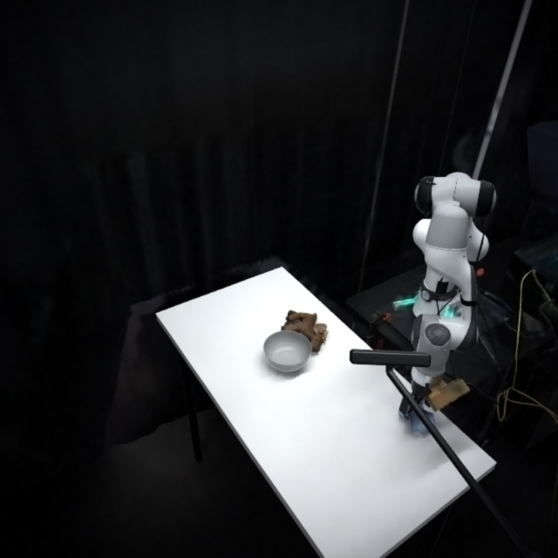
the grey bowl physical width ... 0.17 m
depth at the grey bowl ... 1.86 m
